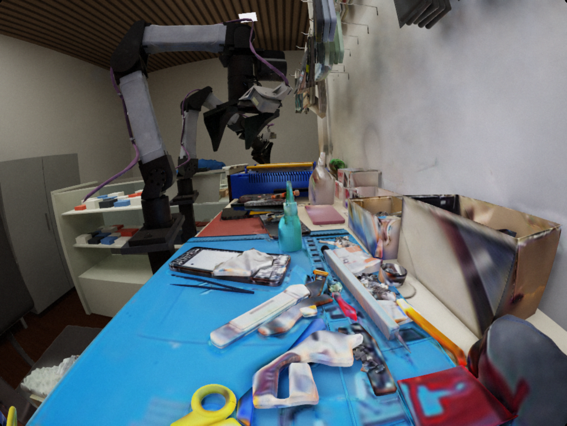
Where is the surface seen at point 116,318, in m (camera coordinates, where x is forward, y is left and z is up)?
(0.194, 0.174, -0.109)

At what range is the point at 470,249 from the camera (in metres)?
0.16

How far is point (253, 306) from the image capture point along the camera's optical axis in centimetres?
22.9

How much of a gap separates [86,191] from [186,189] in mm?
1189

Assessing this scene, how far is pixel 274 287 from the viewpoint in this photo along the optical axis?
0.865 feet

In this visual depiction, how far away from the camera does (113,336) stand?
167 mm

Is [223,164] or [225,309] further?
[223,164]

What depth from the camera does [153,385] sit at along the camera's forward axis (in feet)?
0.41

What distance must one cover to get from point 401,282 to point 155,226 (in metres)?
0.45

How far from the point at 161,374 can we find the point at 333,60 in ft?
1.99

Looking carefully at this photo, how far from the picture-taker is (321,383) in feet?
0.44

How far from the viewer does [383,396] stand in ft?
0.38

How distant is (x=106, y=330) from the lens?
17.3 centimetres

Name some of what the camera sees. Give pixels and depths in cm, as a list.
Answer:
- round tin (394, 275): 23.9 cm
- teal squeeze bottle (290, 221): 35.1 cm
- dark rectangular electronic component (380, 386): 11.9 cm
- open-topped box (473, 283): 15.7 cm
- long grey bar (349, 279): 24.1 cm

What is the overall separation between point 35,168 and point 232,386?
2.19 meters

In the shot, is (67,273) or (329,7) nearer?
(329,7)

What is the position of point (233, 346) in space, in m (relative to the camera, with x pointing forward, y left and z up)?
(0.172, 0.040, -0.107)

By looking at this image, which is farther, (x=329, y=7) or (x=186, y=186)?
(x=186, y=186)
